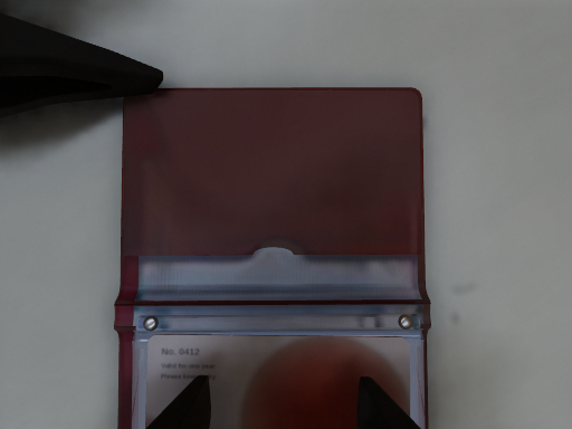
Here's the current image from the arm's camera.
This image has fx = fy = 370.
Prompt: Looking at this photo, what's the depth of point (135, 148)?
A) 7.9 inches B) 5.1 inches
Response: B

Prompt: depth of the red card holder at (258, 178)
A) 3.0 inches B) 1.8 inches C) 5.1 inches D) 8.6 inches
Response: C

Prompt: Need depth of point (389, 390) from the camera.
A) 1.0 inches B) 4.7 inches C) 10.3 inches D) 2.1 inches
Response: B

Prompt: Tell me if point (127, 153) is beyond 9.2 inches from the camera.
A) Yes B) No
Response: B

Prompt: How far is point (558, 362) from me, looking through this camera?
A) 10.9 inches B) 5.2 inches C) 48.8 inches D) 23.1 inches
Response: B

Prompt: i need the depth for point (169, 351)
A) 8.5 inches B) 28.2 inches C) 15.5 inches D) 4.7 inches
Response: D

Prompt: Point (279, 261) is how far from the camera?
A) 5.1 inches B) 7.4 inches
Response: A

